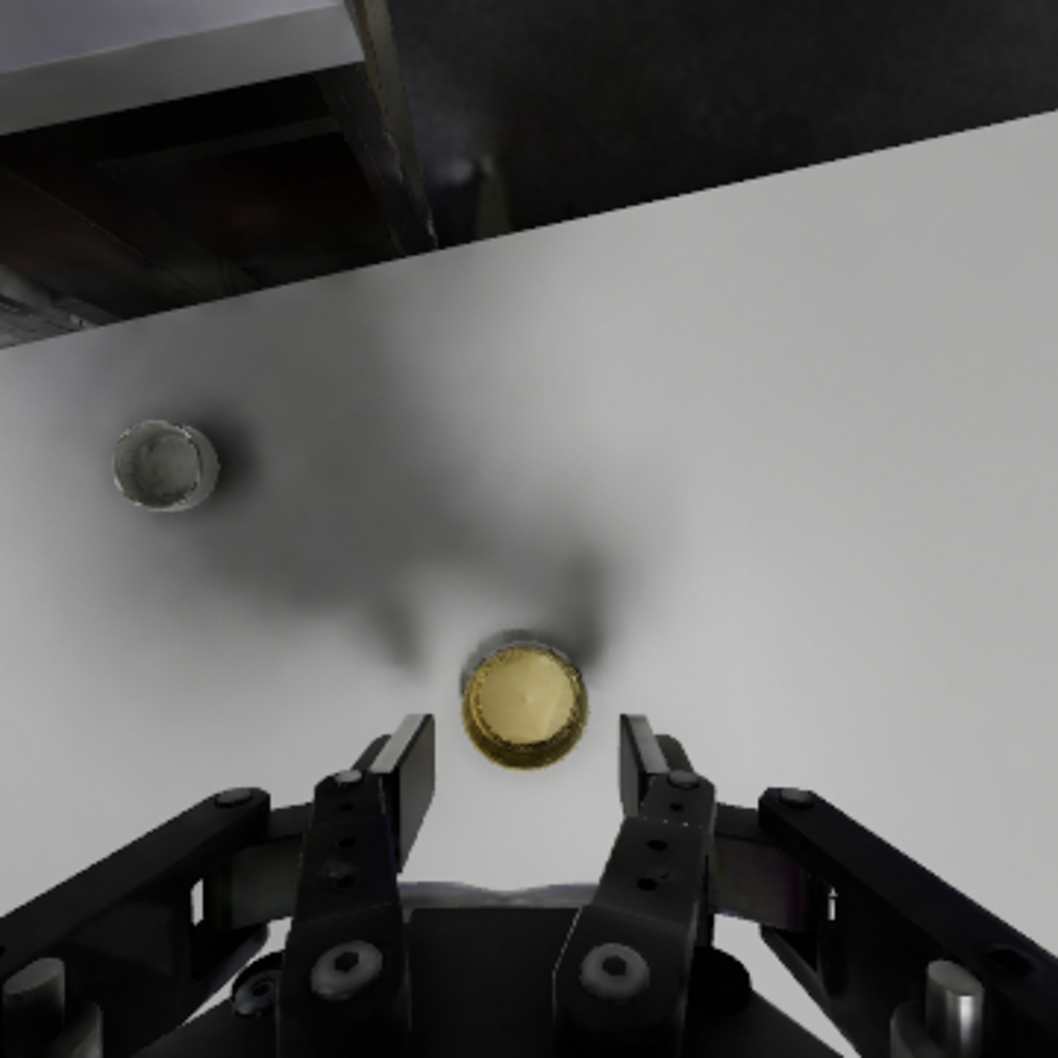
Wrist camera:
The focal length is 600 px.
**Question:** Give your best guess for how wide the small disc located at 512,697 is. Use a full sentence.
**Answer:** The true width of the small disc located at 512,697 is 0.041 meters.

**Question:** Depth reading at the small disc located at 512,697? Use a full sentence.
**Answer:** As far as I can tell, the small disc located at 512,697 is 0.199 meters from the camera.

